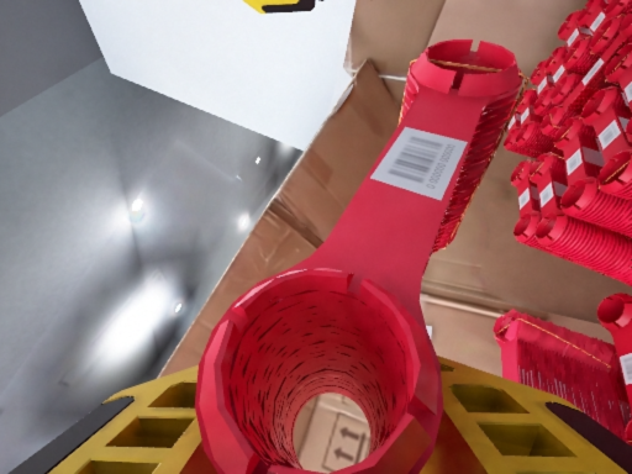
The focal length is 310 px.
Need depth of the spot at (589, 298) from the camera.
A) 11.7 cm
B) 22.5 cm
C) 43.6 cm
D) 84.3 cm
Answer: C)
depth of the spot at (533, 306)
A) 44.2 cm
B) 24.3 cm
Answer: A)
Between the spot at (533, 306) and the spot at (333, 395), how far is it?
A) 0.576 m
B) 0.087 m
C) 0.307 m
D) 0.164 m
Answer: C)
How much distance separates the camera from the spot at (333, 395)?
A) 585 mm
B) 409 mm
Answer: B)
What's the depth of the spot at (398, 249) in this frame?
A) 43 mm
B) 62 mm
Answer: B)
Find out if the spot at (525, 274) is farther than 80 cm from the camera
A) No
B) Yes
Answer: A)
